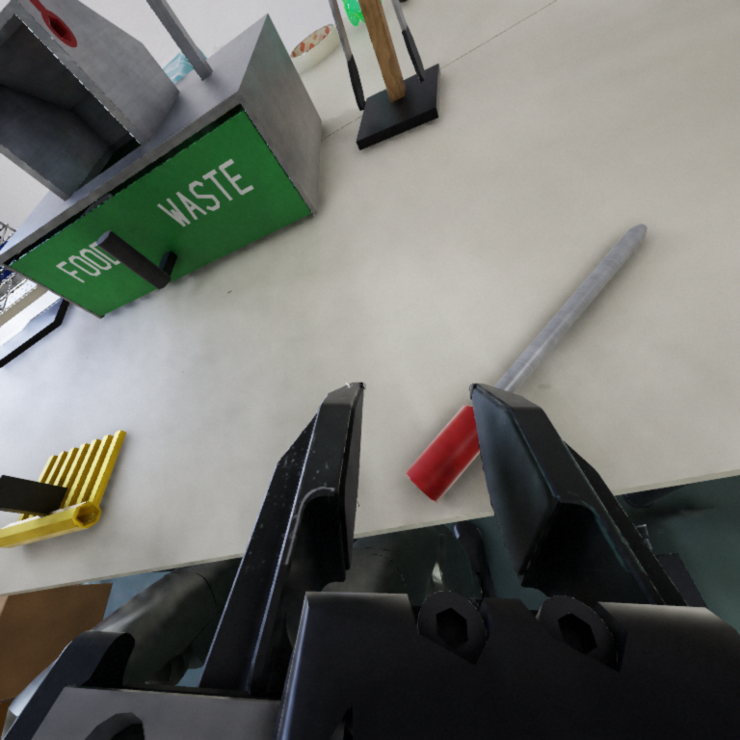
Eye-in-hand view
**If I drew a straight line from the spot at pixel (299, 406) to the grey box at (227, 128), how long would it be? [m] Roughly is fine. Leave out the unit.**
0.20

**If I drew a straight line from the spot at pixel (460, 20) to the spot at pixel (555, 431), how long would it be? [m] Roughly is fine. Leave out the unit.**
0.49

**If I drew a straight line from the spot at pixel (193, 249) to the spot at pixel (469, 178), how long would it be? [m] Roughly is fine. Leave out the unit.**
0.25

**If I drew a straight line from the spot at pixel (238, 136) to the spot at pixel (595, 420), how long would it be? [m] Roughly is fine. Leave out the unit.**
0.28

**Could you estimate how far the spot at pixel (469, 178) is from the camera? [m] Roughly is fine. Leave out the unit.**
0.23

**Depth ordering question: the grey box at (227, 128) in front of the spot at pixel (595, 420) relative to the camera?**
nope

